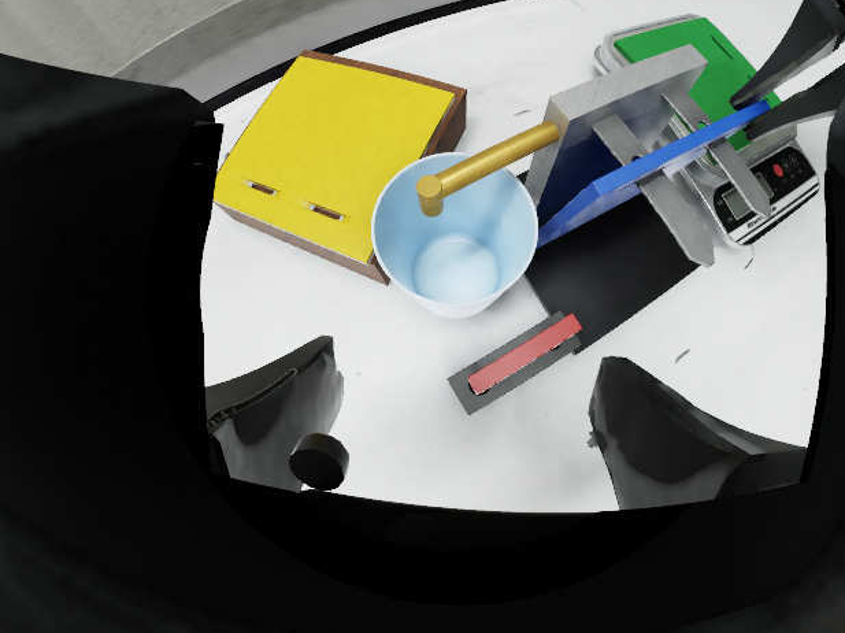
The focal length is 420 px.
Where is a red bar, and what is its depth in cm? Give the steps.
Pixel: (486, 376)
Opposite edges: (471, 387), (577, 321)
Size in pixels = sqrt((577 - 471)^2 + (387 - 321)^2) = 125 px
Real size ≈ 5.9 cm
Distance from the camera = focal length * real size / size in pixels = 420 * 5.9 / 125 = 19.8 cm
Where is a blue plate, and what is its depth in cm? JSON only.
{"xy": [678, 154], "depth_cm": 14.6}
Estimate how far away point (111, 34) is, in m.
0.228
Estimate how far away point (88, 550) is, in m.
0.014
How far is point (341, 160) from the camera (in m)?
0.234
